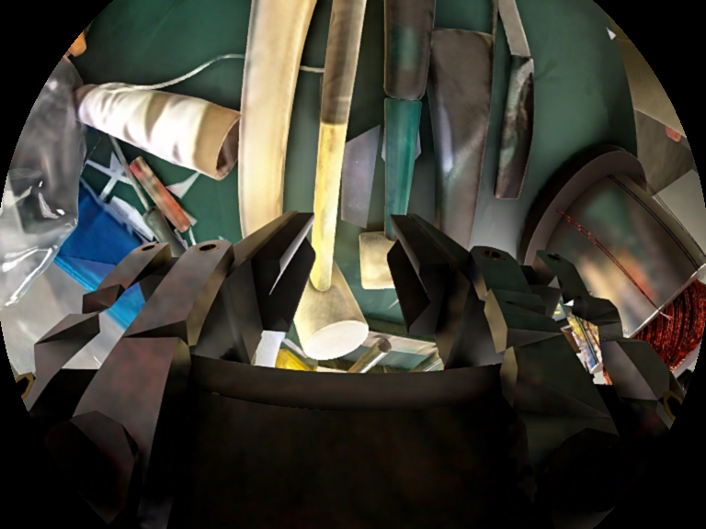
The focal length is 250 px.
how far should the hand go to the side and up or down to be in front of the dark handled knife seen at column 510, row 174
12.3 cm to the right / 3.4 cm up.
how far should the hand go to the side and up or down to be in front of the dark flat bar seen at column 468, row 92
6.8 cm to the right / 8.1 cm up.
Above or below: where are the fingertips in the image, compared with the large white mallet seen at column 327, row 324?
Above.
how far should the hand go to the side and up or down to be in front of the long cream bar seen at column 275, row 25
4.1 cm to the left / 11.5 cm up.
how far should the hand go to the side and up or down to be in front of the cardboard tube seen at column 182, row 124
10.0 cm to the left / 6.6 cm up.
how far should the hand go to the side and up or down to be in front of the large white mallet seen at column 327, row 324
1.7 cm to the left / 6.9 cm down.
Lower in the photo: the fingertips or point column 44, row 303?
Point column 44, row 303.
